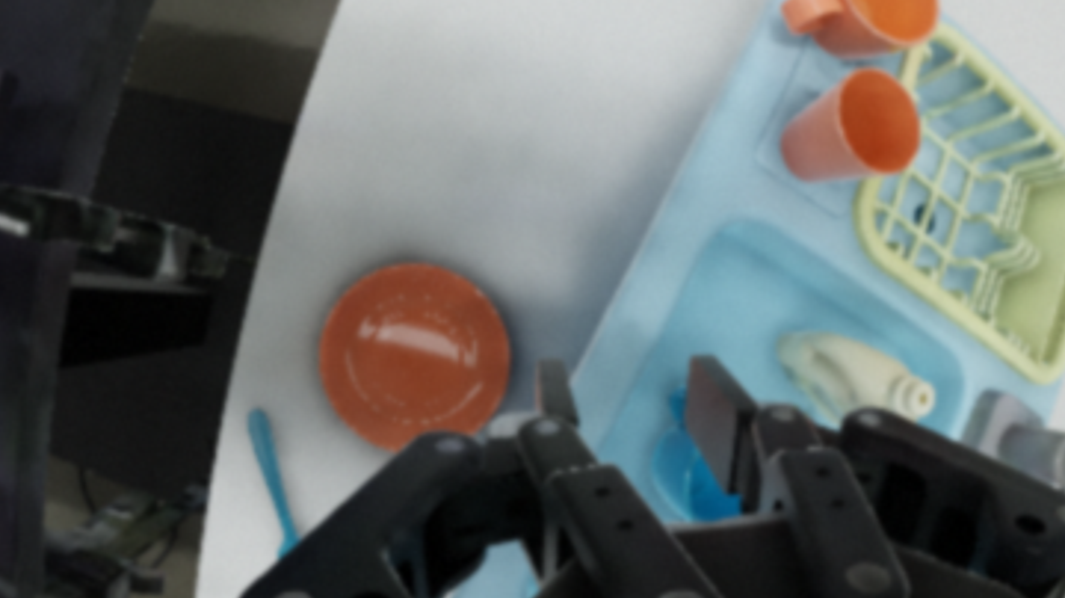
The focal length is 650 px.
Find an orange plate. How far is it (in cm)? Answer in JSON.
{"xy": [374, 347], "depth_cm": 33.1}
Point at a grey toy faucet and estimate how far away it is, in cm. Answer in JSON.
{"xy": [1060, 460], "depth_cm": 21.3}
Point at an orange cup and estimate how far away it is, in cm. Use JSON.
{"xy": [891, 13], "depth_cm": 25.6}
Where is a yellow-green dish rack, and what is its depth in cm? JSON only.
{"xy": [1039, 303], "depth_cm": 28.4}
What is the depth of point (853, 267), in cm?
26.5
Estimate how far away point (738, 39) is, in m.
0.372
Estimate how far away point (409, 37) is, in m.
0.349
